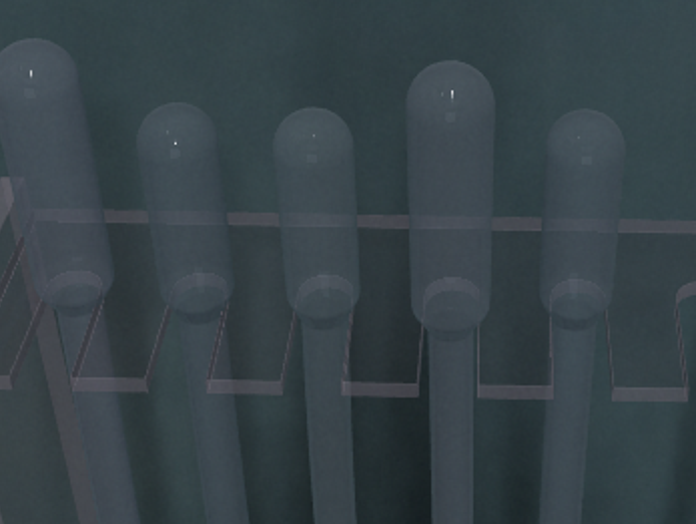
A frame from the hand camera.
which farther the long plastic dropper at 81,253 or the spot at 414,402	the spot at 414,402
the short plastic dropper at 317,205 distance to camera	9.5 inches
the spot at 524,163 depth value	12.0 inches
